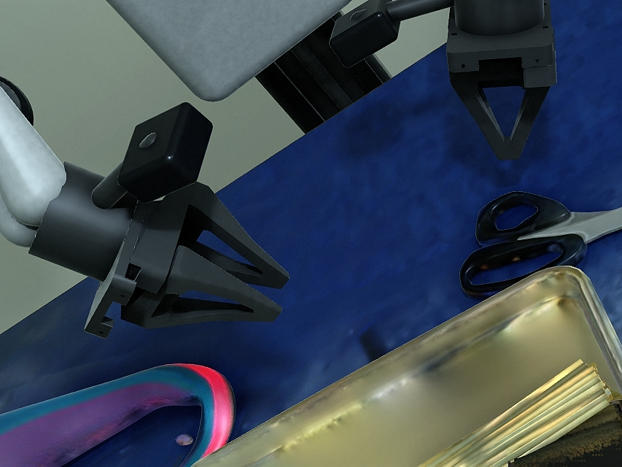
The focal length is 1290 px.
Input: From this vantage point, how far off is pixel x=347, y=98? Answer in a sentence.
Output: It's about 126.3 centimeters away.
Input: From this vantage point, how far off is the thin yellow stick @ x=487, y=456? Answer in a sentence.
Output: It's about 77.3 centimeters away.
Input: From this vantage point, how far off is the black handled scissors @ x=508, y=249? Answer in a sentence.
Output: It's about 88.3 centimeters away.
